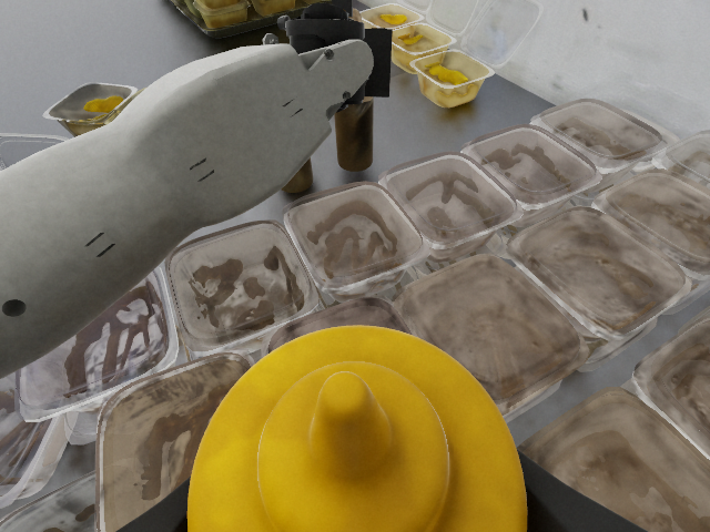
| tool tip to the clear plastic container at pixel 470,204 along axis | 13.0 inches |
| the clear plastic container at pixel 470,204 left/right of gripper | right |
